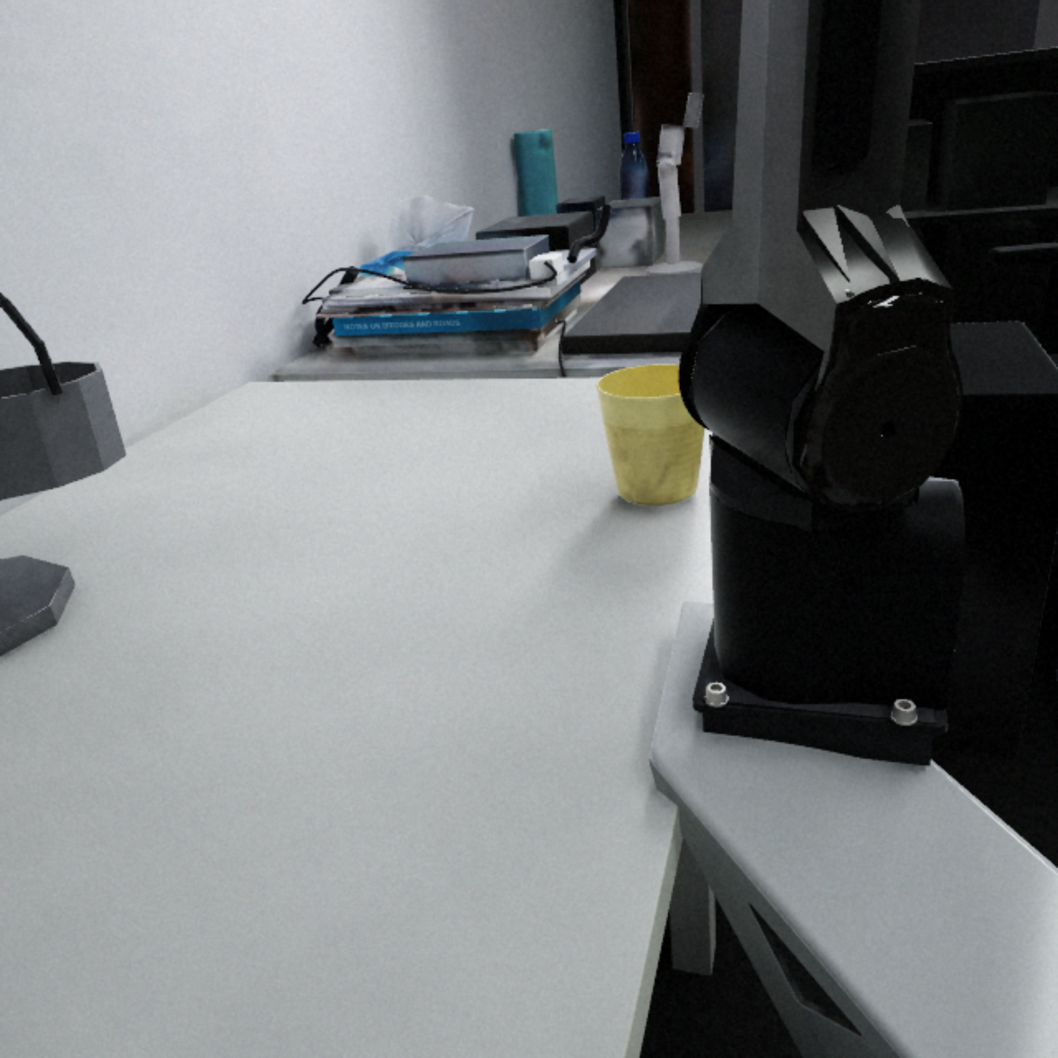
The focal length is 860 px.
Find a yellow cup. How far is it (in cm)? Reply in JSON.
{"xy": [642, 405], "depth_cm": 55.4}
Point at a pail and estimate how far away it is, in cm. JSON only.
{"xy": [70, 397], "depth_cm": 52.9}
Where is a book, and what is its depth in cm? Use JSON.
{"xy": [448, 338], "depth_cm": 104.3}
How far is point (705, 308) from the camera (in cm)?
34.3
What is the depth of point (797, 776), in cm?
34.0
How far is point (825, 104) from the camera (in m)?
0.26
